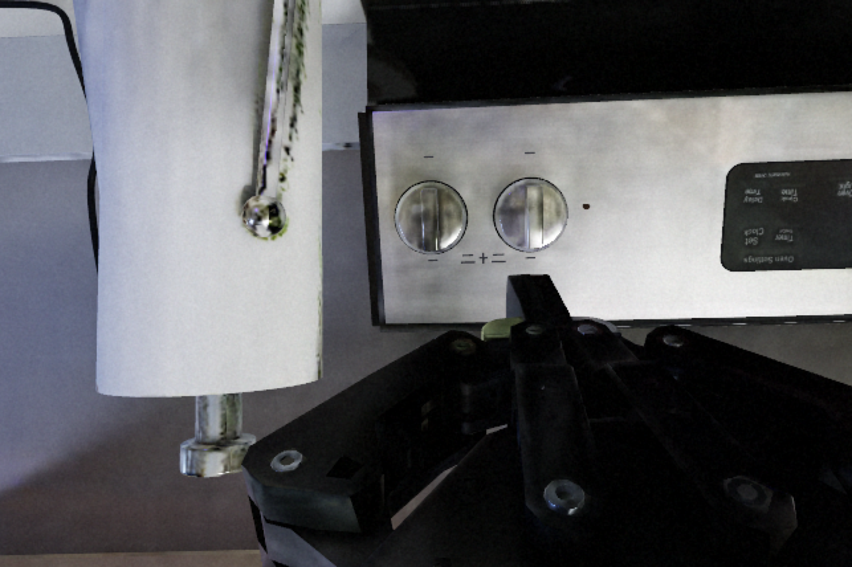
How far does the hand have to reach forward to get level with the paper towel holder located at (268, 209), in cm?
=> 6.9
Shift the hand to face the paper towel holder located at (268, 209): how much over and up or down, in cm? Use signs: + is right and up.
=> -10.1, 1.3
What left-right shift would put the TCP in line with the point at (779, 327), in cm? Positive means right.
=> 28.8
sideways and vertical correction to aim the gripper at the point at (139, 118), in cm? Positive means right and up.
=> -15.7, 4.9
What is the Euclidean distance from the gripper fingertips to the point at (290, 251), in cm?
=> 13.0
How far forward, along the gripper's axis, is the point at (779, 327) from the tips of the jaws, in cm?
=> 26.3
Measure how far the point at (779, 327) sits above or below the gripper's centerline in the wrist view. In cm, please. Count up as positive.
=> -15.3
